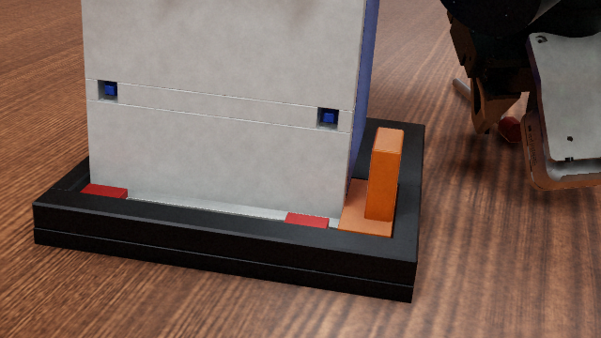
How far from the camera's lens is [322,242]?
28.6cm

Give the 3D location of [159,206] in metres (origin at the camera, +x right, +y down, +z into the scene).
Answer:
(-0.059, 0.016, 0.304)

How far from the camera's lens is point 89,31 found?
0.989 feet

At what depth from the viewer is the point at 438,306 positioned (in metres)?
0.29

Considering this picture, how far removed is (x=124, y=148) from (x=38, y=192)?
0.06m

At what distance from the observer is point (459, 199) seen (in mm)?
379

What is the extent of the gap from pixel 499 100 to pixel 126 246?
218 millimetres

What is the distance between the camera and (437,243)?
0.33 metres

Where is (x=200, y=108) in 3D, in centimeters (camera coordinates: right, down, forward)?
(-4.2, -2.6, 30.7)

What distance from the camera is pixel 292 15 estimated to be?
0.28 metres

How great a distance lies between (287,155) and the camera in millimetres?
308

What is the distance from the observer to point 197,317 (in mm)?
269

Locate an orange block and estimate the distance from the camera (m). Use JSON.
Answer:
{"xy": [377, 202], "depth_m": 0.303}

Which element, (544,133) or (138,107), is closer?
(138,107)

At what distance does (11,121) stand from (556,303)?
1.056 feet

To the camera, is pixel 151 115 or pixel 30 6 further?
pixel 30 6

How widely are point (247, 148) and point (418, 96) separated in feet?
0.84

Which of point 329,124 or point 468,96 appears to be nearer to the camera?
point 329,124
